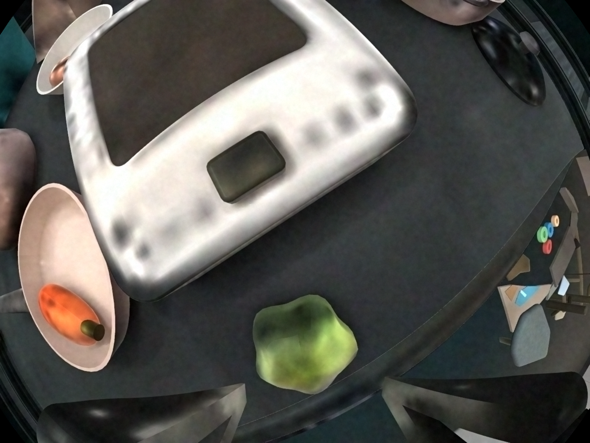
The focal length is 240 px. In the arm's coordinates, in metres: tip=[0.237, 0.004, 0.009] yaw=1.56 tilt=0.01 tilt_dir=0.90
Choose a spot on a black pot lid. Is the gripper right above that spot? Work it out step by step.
Black pot lid: pixel (528, 86)
Spot straight below the gripper: (314, 375)
Gap right in the image ≈ 0.212 m
Gap up in the image ≈ 0.192 m
Image right, in the arm's axes = (cos(yaw), sin(yaw)) = (cos(1.56), sin(1.56)) = (0.011, 1.000)
Image up, in the arm's axes = (-sin(yaw), cos(yaw)) = (-1.000, 0.011)
Move = gap right × image right + gap up × image up = 0.212 × (0.011, 1.000) + 0.192 × (-1.000, 0.011) = (-0.190, 0.214) m
Goal = tip + move = (0.237, 0.004) + (-0.190, 0.214) = (0.047, 0.218) m
Length of the move = √((-0.190)² + 0.214²) = 0.286 m
Lined up (within 0.02 m)? 0.286 ≥ 0.02, so no
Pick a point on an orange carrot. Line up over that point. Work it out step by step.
Orange carrot: pixel (79, 316)
Spot straight below the gripper: (314, 375)
Gap right in the image ≈ -0.145 m
Gap up in the image ≈ 0.005 m
Image right, in the arm's axes = (cos(yaw), sin(yaw)) = (cos(1.56), sin(1.56)) = (0.011, 1.000)
Image up, in the arm's axes = (-sin(yaw), cos(yaw)) = (-1.000, 0.011)
Move = gap right × image right + gap up × image up = -0.145 × (0.011, 1.000) + 0.005 × (-1.000, 0.011) = (-0.007, -0.145) m
Goal = tip + move = (0.237, 0.004) + (-0.007, -0.145) = (0.230, -0.141) m
Length of the move = √((-0.007)² + (-0.145)²) = 0.145 m
Lined up before moving (within 0.02 m)? 0.145 ≥ 0.02, so no
